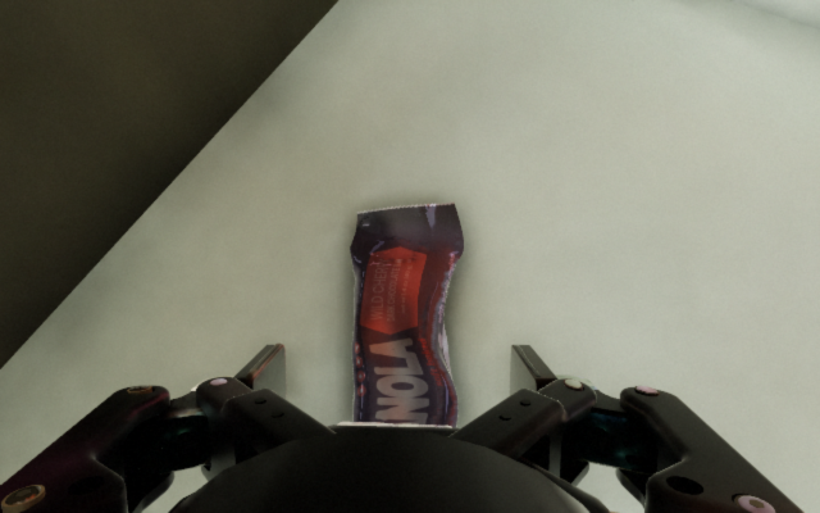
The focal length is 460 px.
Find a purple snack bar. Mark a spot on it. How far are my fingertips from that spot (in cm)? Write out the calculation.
Where the fingertips would meet: at (399, 358), depth ~ 19.0 cm
Purple snack bar: at (387, 334), depth ~ 19.8 cm
Ahead = object depth - fingertip depth = 19.8 - 19.0 = 0.8 cm
Right of the fingertips ~ -0.5 cm
Down from the fingertips ~ -0.9 cm
Distance = sqrt(ahead**2 + right**2 + down**2) = sqrt(0.8**2 + (-0.5)**2 + (-0.9)**2) = 1.3 cm
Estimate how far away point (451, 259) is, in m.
0.219
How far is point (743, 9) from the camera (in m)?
0.310
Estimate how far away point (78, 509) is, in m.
0.078
